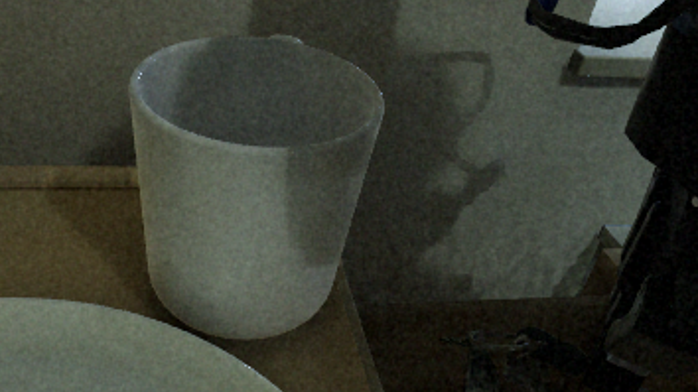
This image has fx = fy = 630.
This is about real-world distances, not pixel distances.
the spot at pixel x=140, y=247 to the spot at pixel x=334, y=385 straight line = 11.3 centimetres.
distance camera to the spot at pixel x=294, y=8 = 41.2 centimetres.
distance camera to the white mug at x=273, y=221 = 21.0 centimetres.
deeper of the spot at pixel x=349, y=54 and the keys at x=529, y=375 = The spot at pixel x=349, y=54.
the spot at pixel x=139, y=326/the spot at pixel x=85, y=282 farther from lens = The spot at pixel x=85, y=282.
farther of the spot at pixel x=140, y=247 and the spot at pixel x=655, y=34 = The spot at pixel x=655, y=34.
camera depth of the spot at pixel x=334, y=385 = 25.2 centimetres.
